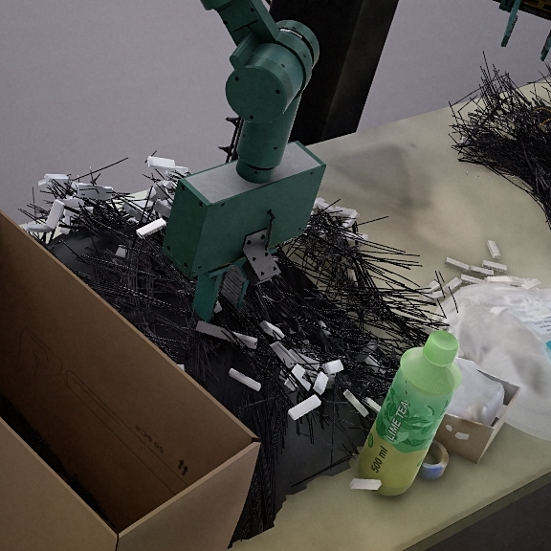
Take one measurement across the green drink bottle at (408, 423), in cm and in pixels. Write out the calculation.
True span ≈ 6.1 cm
Edge pixels: (379, 411), (434, 435)
Span in the image = √((434 − 379)² + (435 − 411)²) = 60 px
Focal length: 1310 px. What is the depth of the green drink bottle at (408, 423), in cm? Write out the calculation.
Depth = focal length × true span / span in the image = 1310 × 6.1 / 60 = 133.2 cm
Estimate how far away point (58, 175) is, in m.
1.53
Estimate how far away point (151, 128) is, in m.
3.17
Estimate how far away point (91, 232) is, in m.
1.49
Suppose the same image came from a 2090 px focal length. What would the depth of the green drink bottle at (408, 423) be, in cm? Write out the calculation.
Depth = focal length × true span / span in the image = 2090 × 6.1 / 60 = 212.5 cm
